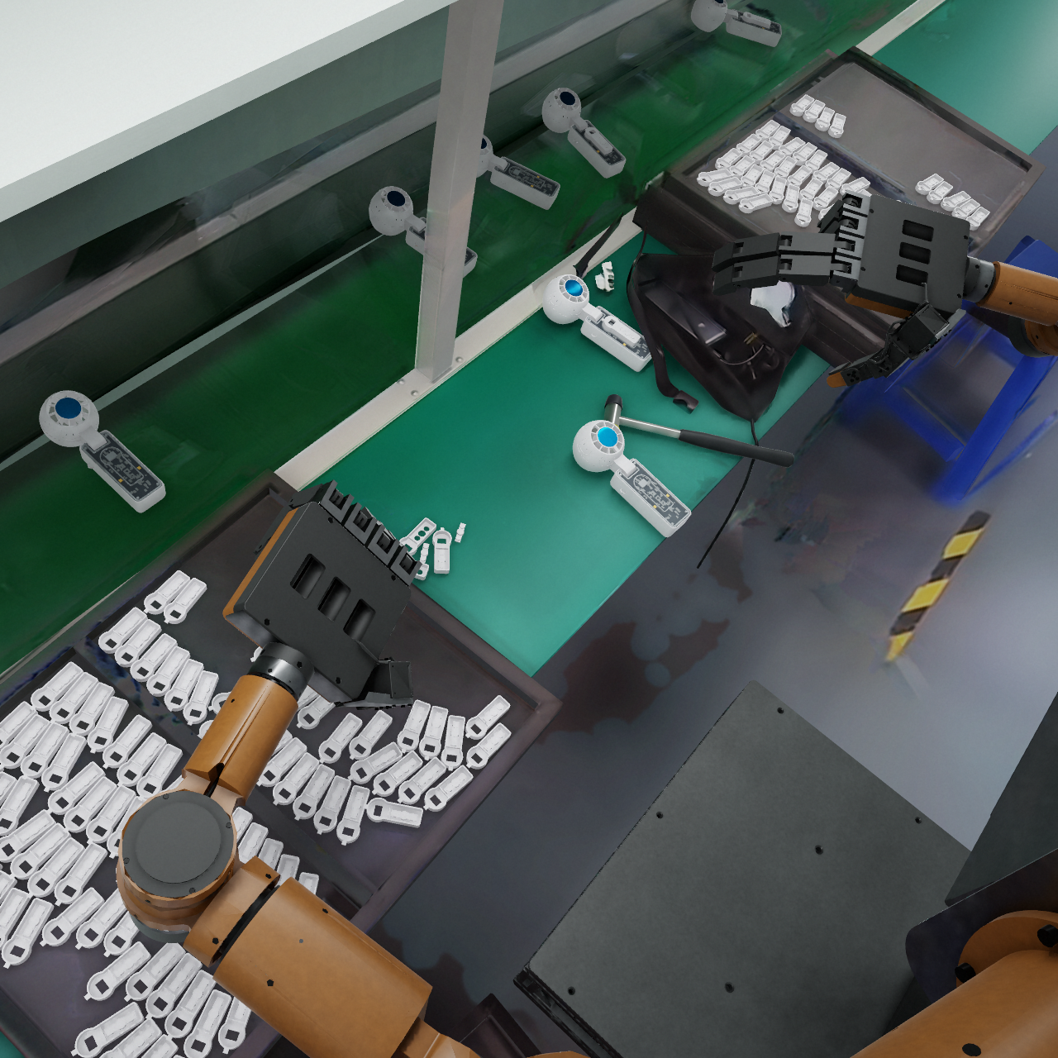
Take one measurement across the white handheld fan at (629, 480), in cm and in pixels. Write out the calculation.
True span ≈ 17.1 cm
Endpoints: (581, 427), (675, 531)
Span in the image = √((675 − 581)² + (531 − 427)²) = 140 px
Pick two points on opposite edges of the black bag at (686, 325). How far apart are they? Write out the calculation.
True span ≈ 23.8 cm
Endpoints: (628, 300), (785, 367)
Span in the image = √((785 − 628)² + (367 − 300)²) = 171 px
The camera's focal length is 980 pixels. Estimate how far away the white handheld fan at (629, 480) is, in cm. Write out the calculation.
Depth = focal length × true span ÷ span in the image = 980 × 17.1 ÷ 140 = 119.7 cm
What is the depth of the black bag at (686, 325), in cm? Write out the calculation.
Depth = focal length × true span ÷ span in the image = 980 × 23.8 ÷ 171 = 136.4 cm
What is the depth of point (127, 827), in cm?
67.4
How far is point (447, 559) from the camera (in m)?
1.13
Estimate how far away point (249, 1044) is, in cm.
82.7
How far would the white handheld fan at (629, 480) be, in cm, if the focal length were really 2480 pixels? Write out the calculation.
Depth = focal length × true span ÷ span in the image = 2480 × 17.1 ÷ 140 = 302.9 cm
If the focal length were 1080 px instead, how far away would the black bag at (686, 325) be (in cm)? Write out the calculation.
Depth = focal length × true span ÷ span in the image = 1080 × 23.8 ÷ 171 = 150.3 cm
